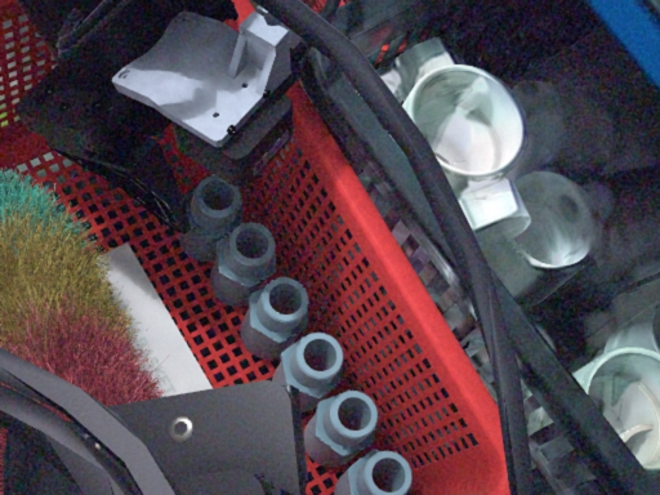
Determine whether the red mesh basket @ (433, 329) is positioned at a distance of less than 30cm from the camera. Answer yes or no. Answer: no
Which one is more distant from the lens: the point at (105, 210) or the point at (531, 325)? Tell me briefly. Answer: I'd go with the point at (105, 210).
Compute the depth of the pipe adapter @ (335, 445) in camera coordinates. No need to be exact. Tell me briefly. Answer: 65cm or so.
